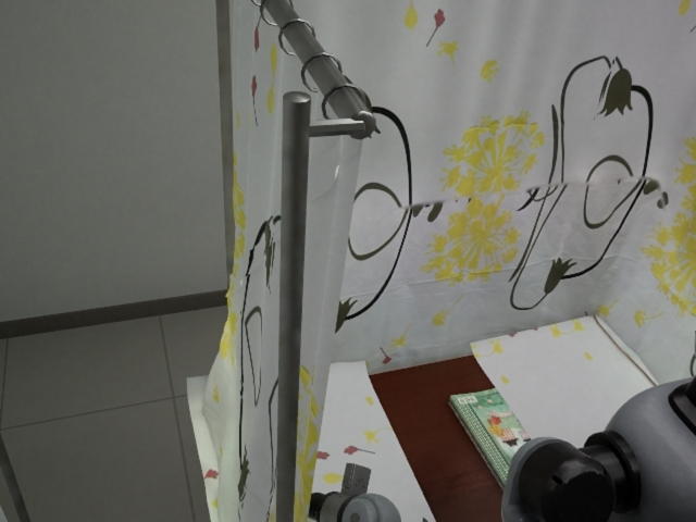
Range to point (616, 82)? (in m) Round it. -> 1.5 m
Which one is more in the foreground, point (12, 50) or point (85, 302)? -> point (12, 50)
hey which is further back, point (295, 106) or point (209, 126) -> point (209, 126)
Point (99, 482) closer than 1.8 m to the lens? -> no
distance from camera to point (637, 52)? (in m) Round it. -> 1.4 m
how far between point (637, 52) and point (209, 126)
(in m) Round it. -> 1.6 m
